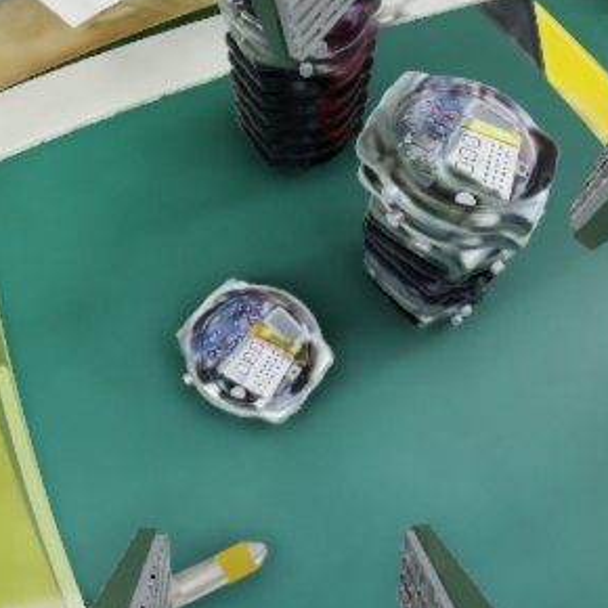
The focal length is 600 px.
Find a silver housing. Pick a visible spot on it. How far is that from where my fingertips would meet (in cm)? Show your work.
Where the fingertips would meet: pixel (284, 566), depth: about 13.7 cm
Silver housing: pixel (258, 374), depth: about 18.6 cm
Forward = object depth - fingertip depth = 18.6 - 13.7 = 4.9 cm
Right of the fingertips: about -0.7 cm
Down from the fingertips: about -4.1 cm
Distance = sqrt(forward^2 + right^2 + down^2) = sqrt(4.9^2 + (-0.7)^2 + (-4.1)^2) = 6.4 cm
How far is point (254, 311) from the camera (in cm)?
20.0
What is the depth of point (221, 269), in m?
0.215
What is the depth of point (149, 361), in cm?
19.8
